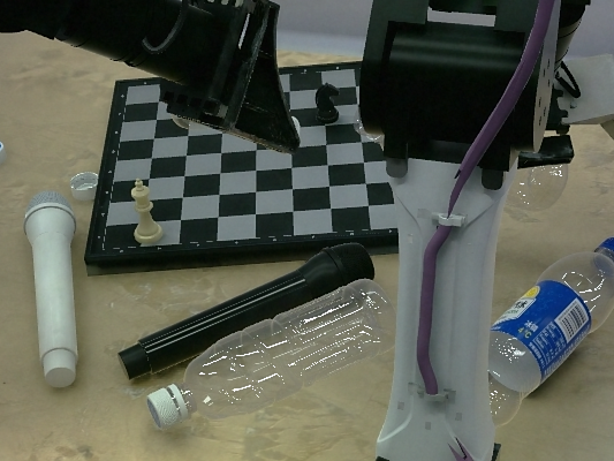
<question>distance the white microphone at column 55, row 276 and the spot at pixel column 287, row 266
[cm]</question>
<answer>Looks like 20.9 cm.</answer>
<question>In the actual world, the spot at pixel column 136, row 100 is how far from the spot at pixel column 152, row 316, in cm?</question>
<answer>Approximately 33.1 cm.</answer>
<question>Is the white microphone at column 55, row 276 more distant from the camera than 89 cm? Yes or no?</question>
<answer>yes</answer>
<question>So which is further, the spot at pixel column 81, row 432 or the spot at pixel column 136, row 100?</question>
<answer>Looks like the spot at pixel column 136, row 100.</answer>
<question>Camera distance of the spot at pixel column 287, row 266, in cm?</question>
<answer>116.1 cm, roughly.</answer>
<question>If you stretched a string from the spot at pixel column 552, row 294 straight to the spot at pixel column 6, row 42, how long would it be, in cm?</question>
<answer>Around 81.7 cm.</answer>
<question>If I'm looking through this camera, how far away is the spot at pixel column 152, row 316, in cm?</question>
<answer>Approximately 112.1 cm.</answer>
